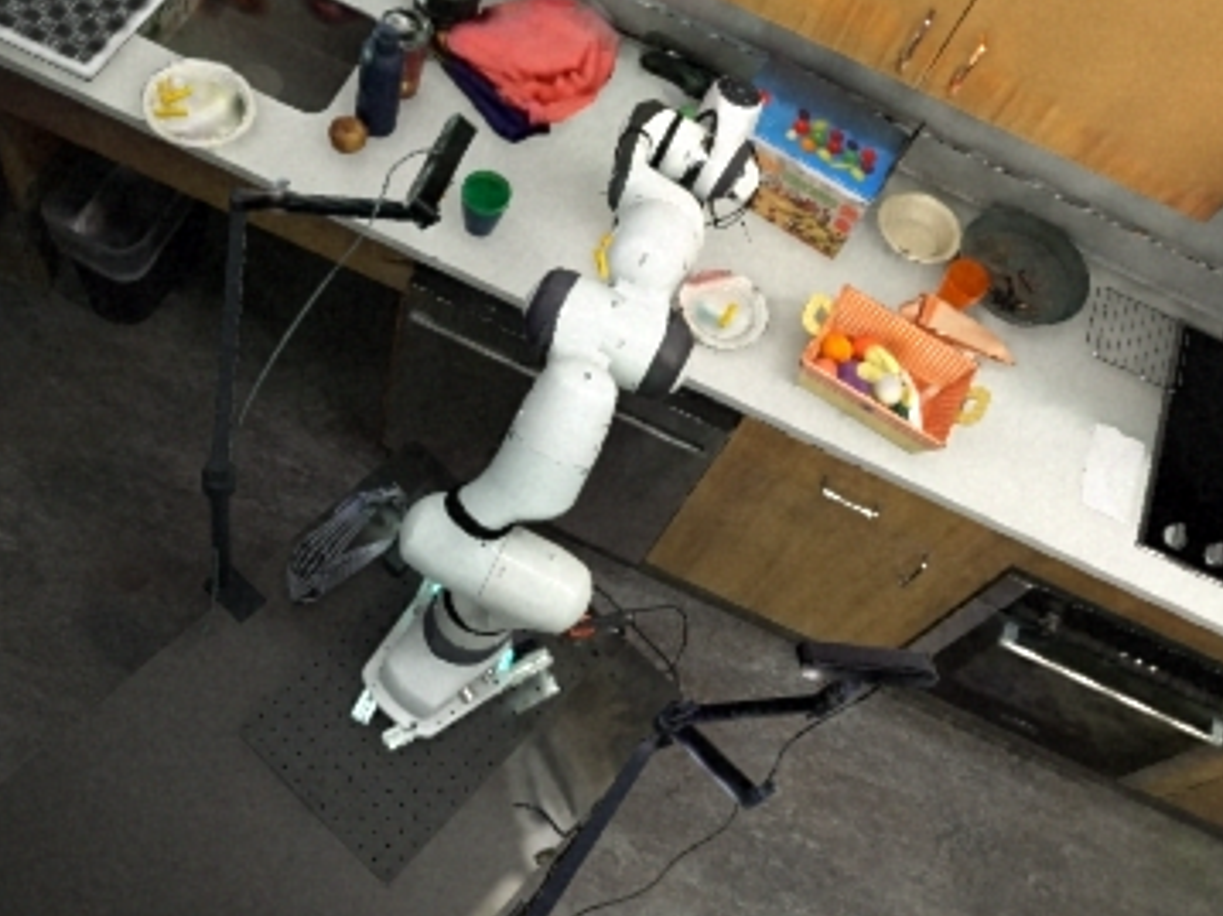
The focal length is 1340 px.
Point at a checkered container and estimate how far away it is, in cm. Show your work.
Pixel: (859, 316)
Opposite edges: (803, 323), (969, 423)
Size in pixels = sqrt((969 - 803)^2 + (423 - 323)^2) = 194 px
Actual size: about 30.8 cm
Depth = focal length * actual size / size in pixels = 1340 * 30.8 / 194 = 212.7 cm
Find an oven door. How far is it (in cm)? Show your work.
Pixel: (1135, 753)
Opposite edges: (926, 628), (1200, 765)
Size in pixels = sqrt((1200 - 926)^2 + (765 - 628)^2) = 306 px
Actual size: about 60.5 cm
Depth = focal length * actual size / size in pixels = 1340 * 60.5 / 306 = 264.9 cm
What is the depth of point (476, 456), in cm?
269.7
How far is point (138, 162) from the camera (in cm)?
231.2
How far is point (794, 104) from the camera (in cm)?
228.8
